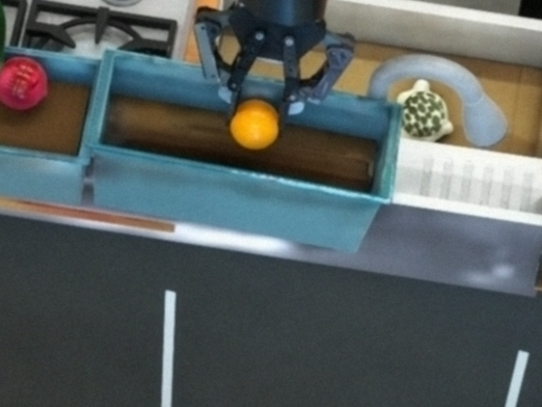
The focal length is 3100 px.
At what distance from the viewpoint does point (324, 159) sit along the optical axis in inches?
105.75

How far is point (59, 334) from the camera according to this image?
304.6 cm

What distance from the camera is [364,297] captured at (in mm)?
2881

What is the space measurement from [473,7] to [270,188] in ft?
3.358

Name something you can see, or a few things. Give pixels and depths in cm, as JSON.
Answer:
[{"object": "grey faucet spout", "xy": [480, 119], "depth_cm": 267.3}, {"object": "orange", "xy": [259, 117], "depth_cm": 263.2}, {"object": "red radish toy", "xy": [27, 77], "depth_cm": 264.7}]

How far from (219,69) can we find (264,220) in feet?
0.510

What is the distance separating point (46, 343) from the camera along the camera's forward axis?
3.066 metres

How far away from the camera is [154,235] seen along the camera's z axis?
281.8cm

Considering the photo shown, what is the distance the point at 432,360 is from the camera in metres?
2.970

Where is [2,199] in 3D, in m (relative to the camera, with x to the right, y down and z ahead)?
(-0.242, -0.003, 2.800)

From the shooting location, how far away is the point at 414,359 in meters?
2.974

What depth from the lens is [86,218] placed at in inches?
110.41

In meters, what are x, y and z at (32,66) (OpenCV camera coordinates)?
(-0.204, -0.117, 2.654)
